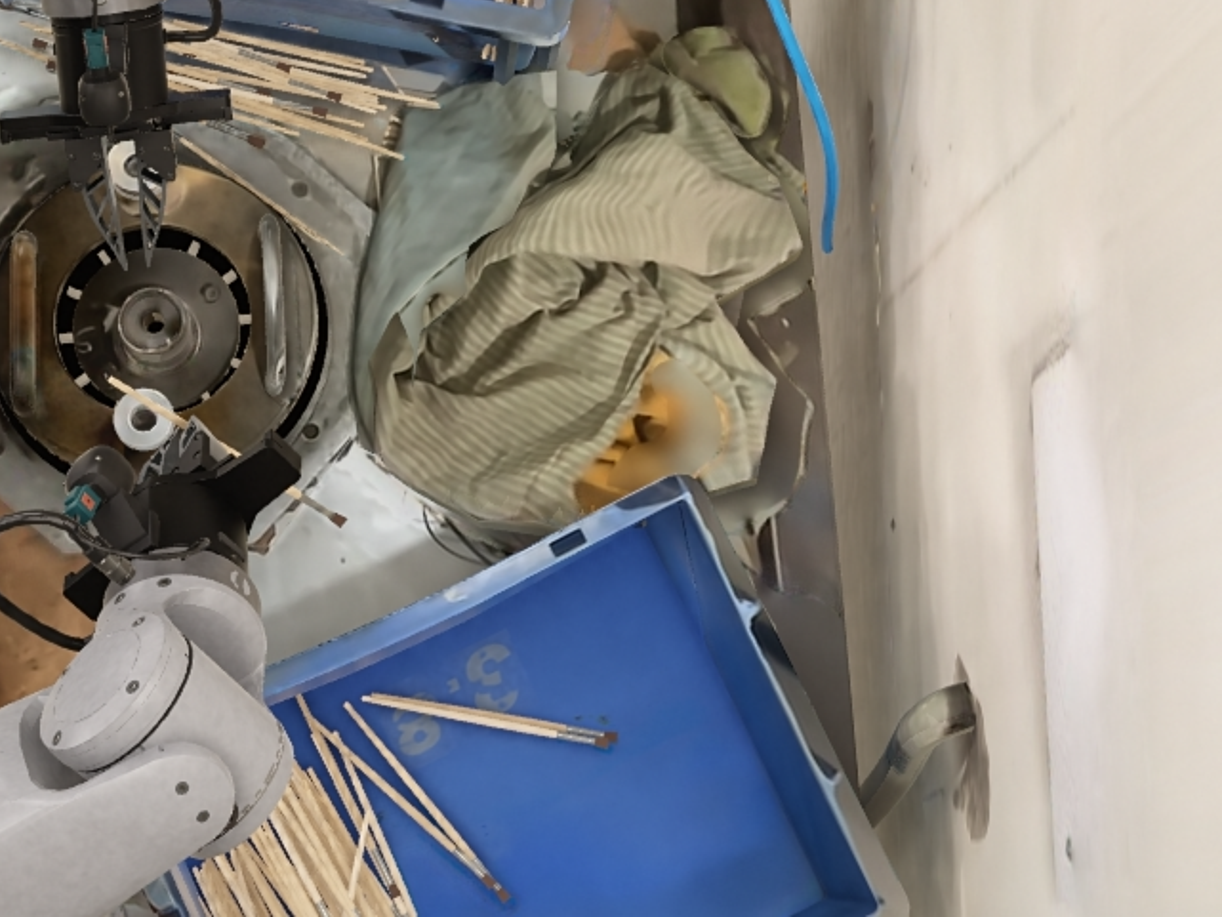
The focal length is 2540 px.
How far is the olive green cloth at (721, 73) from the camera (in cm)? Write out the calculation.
Real span ~ 8.6 cm
Edges: (680, 34), (769, 118)
Apparent span = sqrt((769 - 680)**2 + (118 - 34)**2) = 122 px
Depth = focal length * real span / apparent span = 2540 * 8.6 / 122 = 179.0 cm
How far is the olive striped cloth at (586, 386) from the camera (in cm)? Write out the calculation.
Real span ~ 31.4 cm
Edges: (462, 518), (779, 182)
Apparent span = sqrt((779 - 462)**2 + (518 - 182)**2) = 462 px
Depth = focal length * real span / apparent span = 2540 * 31.4 / 462 = 172.6 cm
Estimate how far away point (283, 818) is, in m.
1.624
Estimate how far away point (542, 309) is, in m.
1.690
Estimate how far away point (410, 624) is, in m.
1.558
